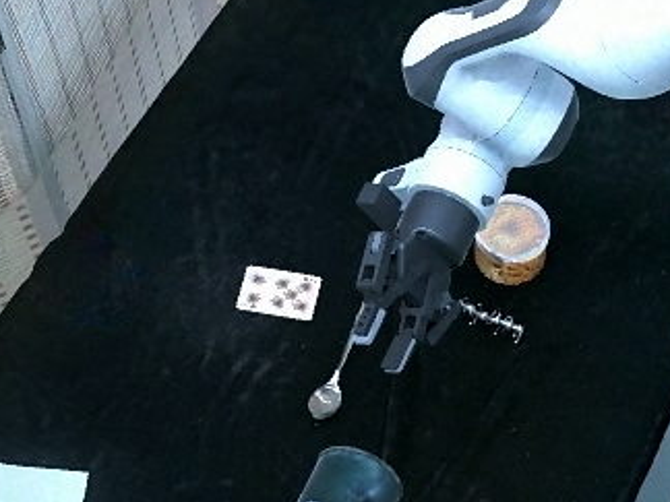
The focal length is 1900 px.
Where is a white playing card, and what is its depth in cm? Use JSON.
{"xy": [286, 294], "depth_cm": 215.6}
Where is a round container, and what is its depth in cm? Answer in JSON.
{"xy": [486, 263], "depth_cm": 216.4}
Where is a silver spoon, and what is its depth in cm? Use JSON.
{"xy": [323, 395], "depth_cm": 208.8}
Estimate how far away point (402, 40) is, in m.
2.37
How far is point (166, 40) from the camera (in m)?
2.83
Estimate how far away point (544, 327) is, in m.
2.16
